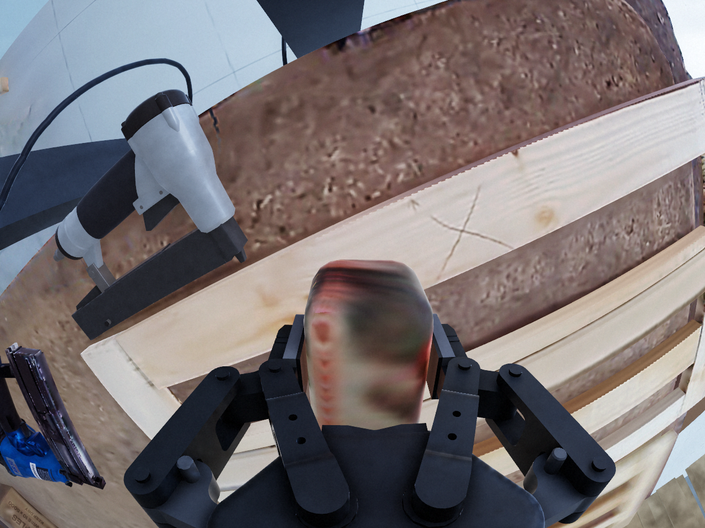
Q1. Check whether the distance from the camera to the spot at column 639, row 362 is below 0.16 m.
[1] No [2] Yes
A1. [1]

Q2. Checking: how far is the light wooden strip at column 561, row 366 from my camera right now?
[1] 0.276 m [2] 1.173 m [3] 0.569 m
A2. [1]

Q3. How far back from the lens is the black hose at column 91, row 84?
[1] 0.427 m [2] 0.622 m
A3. [1]

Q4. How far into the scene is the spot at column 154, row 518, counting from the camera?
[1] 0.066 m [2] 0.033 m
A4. [1]

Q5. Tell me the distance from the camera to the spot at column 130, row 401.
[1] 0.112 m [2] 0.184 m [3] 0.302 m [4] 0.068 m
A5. [3]

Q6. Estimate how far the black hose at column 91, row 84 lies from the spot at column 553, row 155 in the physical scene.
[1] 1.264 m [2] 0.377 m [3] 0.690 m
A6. [3]

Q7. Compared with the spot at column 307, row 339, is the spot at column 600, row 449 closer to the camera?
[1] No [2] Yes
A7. [2]

